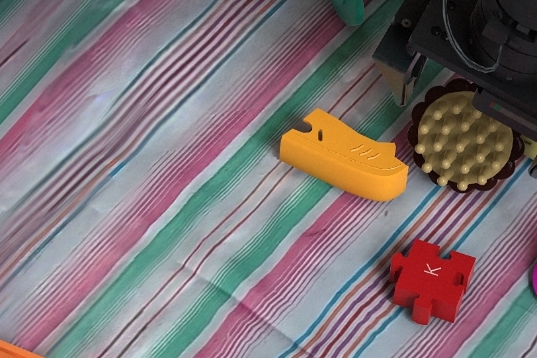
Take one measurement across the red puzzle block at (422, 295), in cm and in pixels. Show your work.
True size ≈ 4.6 cm
Edge pixels: (414, 322), (438, 246)
Size in the image = √((438 - 414)² + (322 - 246)²) = 80 px
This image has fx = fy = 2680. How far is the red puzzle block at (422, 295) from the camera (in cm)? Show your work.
Depth = focal length · true size / size in the image = 2680 · 4.6 / 80 = 154.1 cm
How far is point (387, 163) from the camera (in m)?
1.520
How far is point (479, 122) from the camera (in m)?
1.518
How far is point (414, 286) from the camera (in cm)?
147.7
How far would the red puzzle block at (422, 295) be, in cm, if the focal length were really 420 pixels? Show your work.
Depth = focal length · true size / size in the image = 420 · 4.6 / 80 = 24.1 cm
